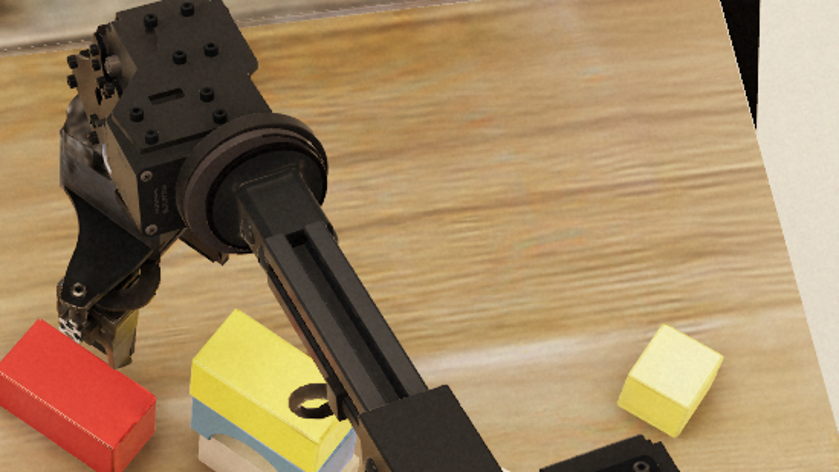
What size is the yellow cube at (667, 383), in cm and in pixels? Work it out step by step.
Real size ≈ 4.0 cm
Edges: (645, 421), (693, 339)
Size in pixels = sqrt((693 - 645)^2 + (421 - 339)^2) = 95 px
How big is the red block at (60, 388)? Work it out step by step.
Real size ≈ 6.7 cm
Edges: (7, 352), (143, 445)
Size in pixels = sqrt((143 - 7)^2 + (445 - 352)^2) = 165 px
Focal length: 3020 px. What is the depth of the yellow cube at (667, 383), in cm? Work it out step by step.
Depth = focal length * real size / size in pixels = 3020 * 4.0 / 95 = 127.2 cm
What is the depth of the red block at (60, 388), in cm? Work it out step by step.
Depth = focal length * real size / size in pixels = 3020 * 6.7 / 165 = 122.6 cm
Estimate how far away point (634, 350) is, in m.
1.279
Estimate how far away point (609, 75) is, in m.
1.340
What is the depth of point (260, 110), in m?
0.950
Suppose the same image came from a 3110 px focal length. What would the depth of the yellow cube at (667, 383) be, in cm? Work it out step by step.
Depth = focal length * real size / size in pixels = 3110 * 4.0 / 95 = 130.9 cm
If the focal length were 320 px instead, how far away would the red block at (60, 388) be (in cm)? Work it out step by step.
Depth = focal length * real size / size in pixels = 320 * 6.7 / 165 = 13.0 cm
